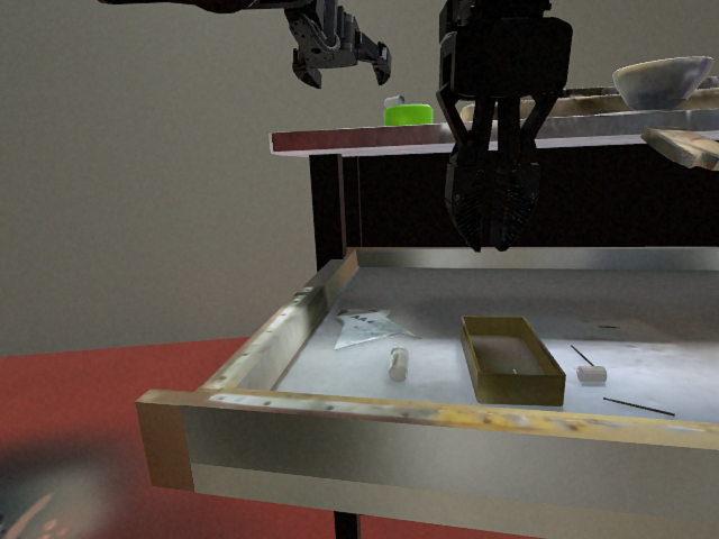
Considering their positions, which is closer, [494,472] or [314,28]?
[494,472]

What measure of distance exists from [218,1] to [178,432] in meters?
0.306

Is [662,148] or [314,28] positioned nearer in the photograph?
[662,148]

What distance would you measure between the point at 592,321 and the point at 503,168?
0.245 metres

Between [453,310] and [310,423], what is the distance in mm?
305

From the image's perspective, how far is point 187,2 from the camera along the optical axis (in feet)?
0.979

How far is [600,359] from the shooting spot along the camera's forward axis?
14.83 inches

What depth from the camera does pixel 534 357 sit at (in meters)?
0.373

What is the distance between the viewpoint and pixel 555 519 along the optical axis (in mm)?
238

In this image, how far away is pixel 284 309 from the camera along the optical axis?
0.445 meters

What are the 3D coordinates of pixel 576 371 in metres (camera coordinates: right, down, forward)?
(0.185, 0.086, 0.347)

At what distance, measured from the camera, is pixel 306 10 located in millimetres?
485

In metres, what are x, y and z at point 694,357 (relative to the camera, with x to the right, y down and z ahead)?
(0.307, 0.081, 0.373)

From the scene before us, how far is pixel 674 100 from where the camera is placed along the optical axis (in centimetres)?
42.7

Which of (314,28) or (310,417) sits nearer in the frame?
(310,417)

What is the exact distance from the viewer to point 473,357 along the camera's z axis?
33.5 centimetres

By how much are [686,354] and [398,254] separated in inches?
17.24
